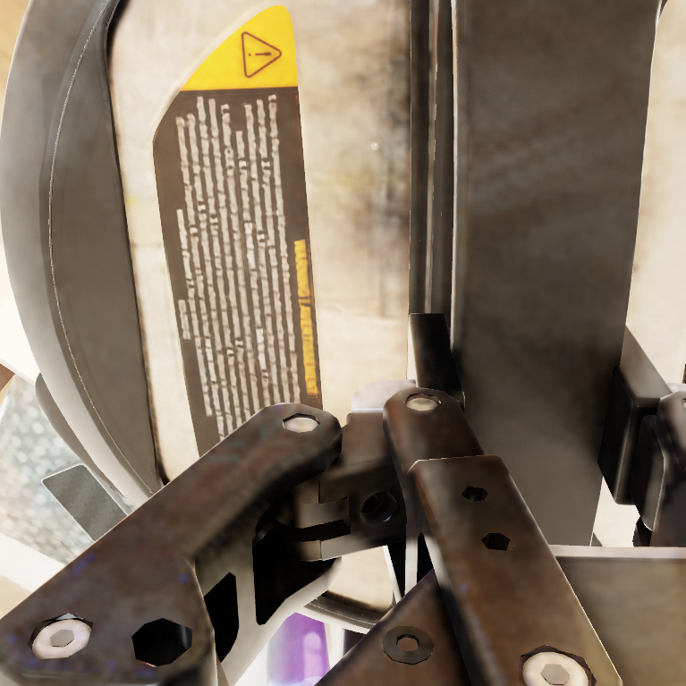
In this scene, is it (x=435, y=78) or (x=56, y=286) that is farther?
(x=56, y=286)

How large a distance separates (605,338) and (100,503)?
0.941 metres

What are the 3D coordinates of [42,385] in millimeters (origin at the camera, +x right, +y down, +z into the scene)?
(-108, 15, 292)

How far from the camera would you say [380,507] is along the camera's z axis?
0.414ft

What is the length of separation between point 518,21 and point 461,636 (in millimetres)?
96

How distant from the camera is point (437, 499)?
0.306ft

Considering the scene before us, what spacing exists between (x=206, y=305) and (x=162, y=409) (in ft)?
0.113

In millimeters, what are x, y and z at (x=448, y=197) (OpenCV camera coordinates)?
(22, -30, 168)

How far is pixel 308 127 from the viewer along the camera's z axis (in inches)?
6.95

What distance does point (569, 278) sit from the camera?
137mm

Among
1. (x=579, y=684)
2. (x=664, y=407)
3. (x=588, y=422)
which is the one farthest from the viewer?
(x=588, y=422)

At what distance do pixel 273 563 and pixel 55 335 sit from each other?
108 millimetres

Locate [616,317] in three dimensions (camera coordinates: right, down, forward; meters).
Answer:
(0.047, -0.004, 0.139)

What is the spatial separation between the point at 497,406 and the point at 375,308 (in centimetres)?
5.3

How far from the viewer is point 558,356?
14.1 centimetres

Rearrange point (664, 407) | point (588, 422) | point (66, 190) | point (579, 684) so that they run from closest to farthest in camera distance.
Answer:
point (579, 684), point (664, 407), point (588, 422), point (66, 190)

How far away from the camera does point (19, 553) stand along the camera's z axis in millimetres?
1251

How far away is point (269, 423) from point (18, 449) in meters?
0.956

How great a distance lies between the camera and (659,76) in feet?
0.552

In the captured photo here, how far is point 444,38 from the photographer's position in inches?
6.13

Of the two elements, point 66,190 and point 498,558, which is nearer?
point 498,558

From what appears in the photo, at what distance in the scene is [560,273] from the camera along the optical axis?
136 mm
